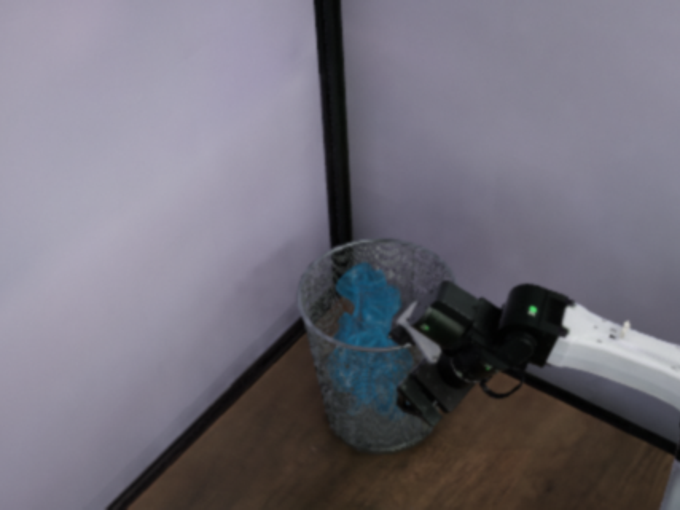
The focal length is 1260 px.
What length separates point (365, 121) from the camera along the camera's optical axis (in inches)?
79.21

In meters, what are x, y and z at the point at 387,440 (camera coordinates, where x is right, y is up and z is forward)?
(0.075, -0.291, 1.967)

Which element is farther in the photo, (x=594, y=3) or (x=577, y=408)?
(x=577, y=408)

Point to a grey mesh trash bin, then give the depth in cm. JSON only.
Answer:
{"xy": [362, 439], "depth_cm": 192.7}

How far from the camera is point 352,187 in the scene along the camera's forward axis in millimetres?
2127

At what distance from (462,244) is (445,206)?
7.4 cm

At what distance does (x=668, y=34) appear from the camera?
1572mm

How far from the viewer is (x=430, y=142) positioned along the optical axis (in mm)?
1948

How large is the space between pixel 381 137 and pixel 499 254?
0.868ft

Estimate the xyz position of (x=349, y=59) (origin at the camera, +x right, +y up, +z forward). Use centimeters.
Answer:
(1.5, 30.3, 195.1)

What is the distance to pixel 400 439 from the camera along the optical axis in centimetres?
196.8

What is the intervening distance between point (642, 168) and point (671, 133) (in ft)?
0.261

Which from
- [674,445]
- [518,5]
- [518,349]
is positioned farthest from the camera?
[674,445]

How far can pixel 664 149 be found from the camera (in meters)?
1.679

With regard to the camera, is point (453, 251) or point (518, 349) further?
point (453, 251)

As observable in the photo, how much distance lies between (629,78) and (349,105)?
517 mm

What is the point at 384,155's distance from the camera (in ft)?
6.662

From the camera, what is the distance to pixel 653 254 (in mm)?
1801
